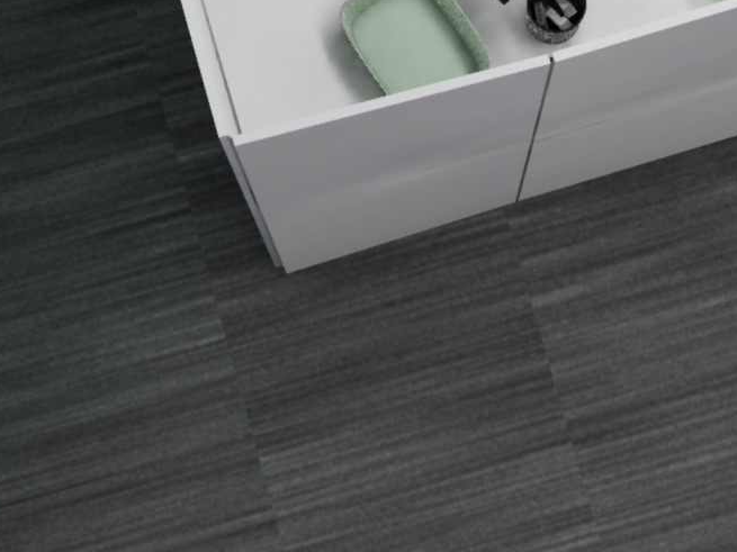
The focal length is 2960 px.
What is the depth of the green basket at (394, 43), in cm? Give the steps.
Real span: about 16.2 cm
Edges: (365, 67), (458, 5)
Span in the image = sqrt((458 - 365)^2 + (67 - 5)^2) = 112 px
Distance = focal length * real span / span in the image = 2960 * 16.2 / 112 = 428.1 cm
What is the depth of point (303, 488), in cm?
484.6
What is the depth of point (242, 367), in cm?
487.1
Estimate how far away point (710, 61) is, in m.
3.92
